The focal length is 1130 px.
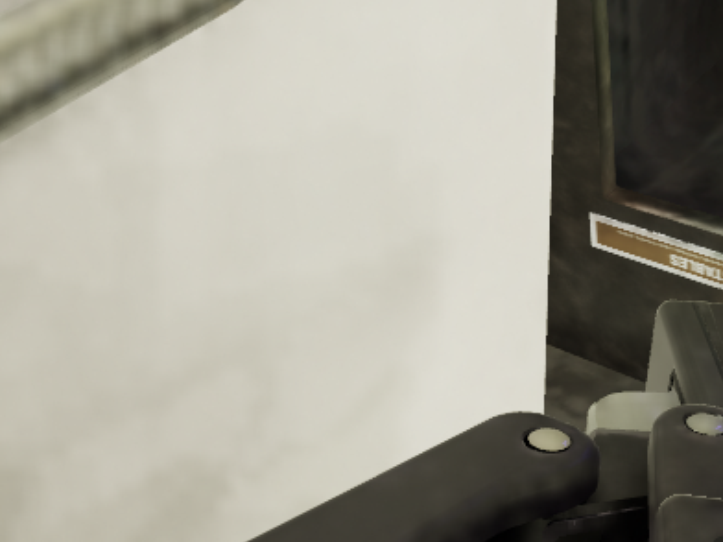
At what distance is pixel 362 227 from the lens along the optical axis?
0.189 meters

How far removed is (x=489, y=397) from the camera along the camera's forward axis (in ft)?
0.840

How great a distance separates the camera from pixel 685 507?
9.8cm

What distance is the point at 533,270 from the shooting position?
0.247 meters

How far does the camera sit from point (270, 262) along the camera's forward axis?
174 mm

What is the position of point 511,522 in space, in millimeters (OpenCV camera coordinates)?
(15, 25, 110)

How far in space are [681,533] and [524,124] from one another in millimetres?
134

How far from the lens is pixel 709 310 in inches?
6.17

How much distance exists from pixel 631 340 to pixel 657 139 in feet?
0.583

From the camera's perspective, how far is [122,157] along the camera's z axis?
143 millimetres

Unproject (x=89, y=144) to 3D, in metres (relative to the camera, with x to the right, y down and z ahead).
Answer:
(-0.032, -0.015, 0.138)

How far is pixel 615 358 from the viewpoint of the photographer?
989mm

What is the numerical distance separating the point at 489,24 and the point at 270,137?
5.3 centimetres

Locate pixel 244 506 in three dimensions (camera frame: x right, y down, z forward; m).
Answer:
(-0.020, 0.040, 0.195)

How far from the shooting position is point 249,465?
191 millimetres

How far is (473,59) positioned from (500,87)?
0.50 inches
